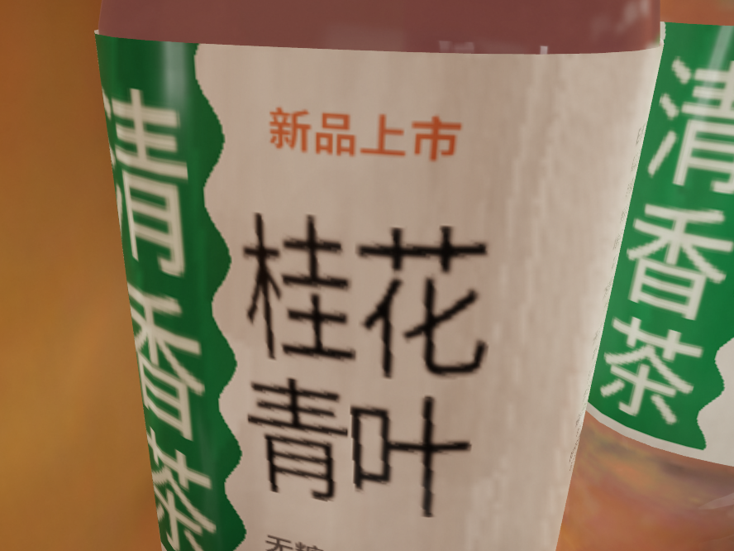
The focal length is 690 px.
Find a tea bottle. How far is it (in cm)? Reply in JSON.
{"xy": [304, 235], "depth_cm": 6.3}
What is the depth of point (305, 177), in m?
0.061
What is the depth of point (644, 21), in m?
0.059
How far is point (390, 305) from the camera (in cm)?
6.4
